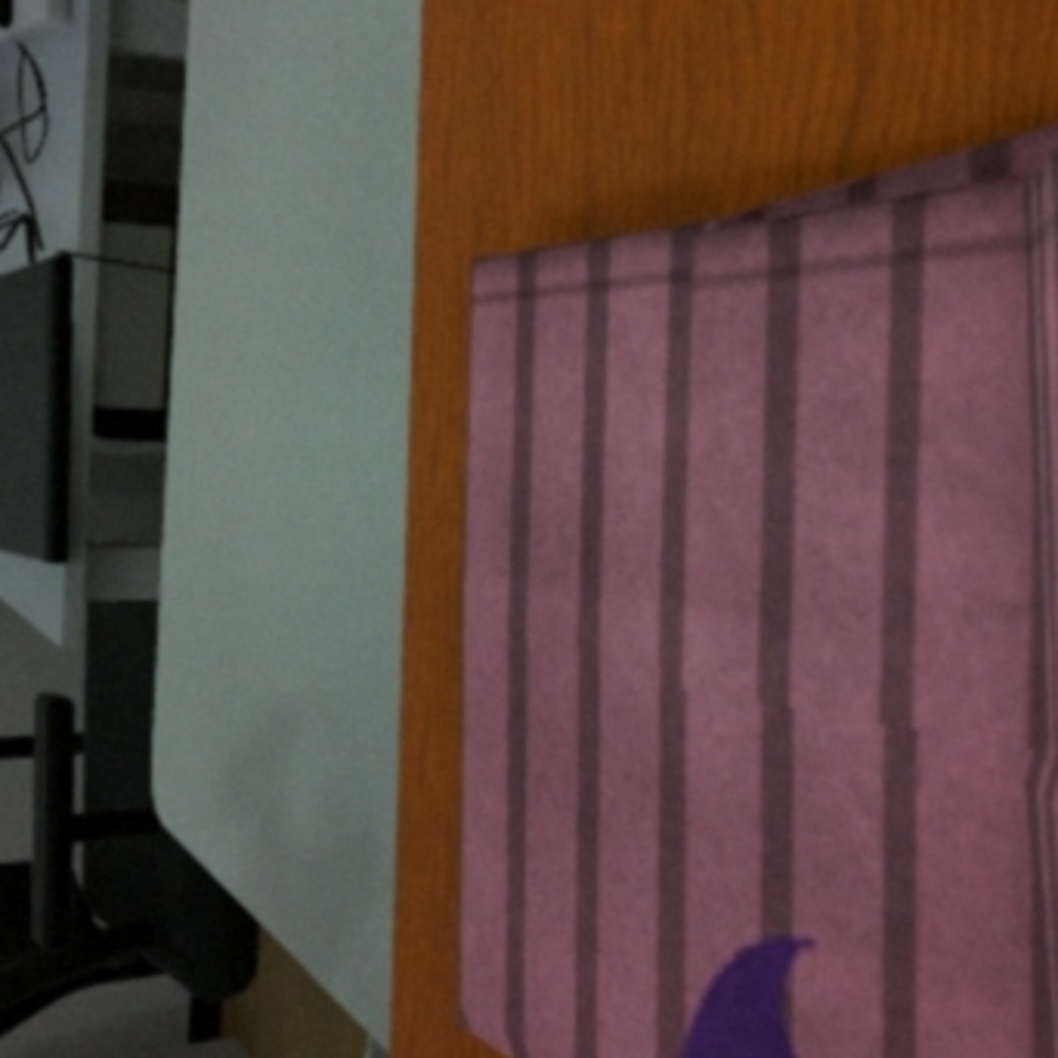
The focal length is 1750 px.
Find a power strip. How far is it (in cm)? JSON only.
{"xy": [20, 13], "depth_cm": 160.3}
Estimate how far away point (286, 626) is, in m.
0.728
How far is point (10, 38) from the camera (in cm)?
166.9
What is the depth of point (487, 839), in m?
0.309
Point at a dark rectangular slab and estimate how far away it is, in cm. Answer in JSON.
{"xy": [29, 403], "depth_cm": 158.3}
